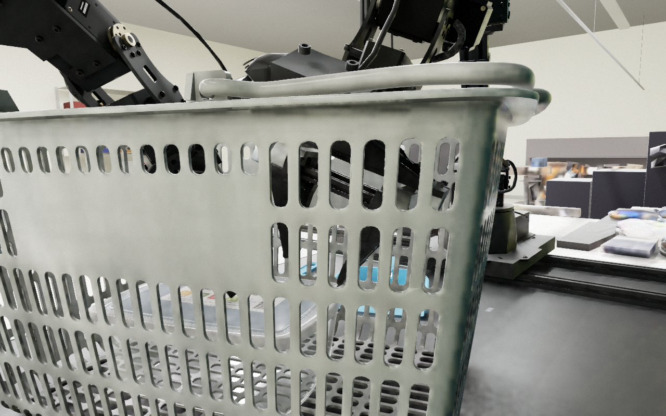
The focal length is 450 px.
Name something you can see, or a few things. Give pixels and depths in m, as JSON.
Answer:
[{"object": "dark grey slab", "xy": [597, 235], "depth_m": 1.239}, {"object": "grey basket", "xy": [109, 232], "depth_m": 0.276}]

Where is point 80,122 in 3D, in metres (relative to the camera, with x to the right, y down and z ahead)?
(-0.150, -0.050, 0.266)

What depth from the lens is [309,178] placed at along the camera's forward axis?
1.141 ft

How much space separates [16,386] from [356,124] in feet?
1.452

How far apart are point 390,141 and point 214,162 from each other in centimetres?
9.6

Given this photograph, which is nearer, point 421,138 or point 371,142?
point 421,138

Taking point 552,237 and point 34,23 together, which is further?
point 552,237

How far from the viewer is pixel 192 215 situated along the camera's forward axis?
25.2 centimetres

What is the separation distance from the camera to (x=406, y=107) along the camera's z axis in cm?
20.0

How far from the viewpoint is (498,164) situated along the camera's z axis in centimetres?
26.5

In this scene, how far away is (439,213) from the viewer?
20.7 cm

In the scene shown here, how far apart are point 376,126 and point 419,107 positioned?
0.021 m

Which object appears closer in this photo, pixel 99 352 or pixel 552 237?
pixel 99 352

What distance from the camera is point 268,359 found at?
10.07 inches

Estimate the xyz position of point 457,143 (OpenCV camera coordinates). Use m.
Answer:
(0.133, -0.069, 0.480)

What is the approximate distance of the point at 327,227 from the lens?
22.5 centimetres

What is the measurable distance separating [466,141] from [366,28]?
16.7cm

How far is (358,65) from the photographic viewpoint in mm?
232
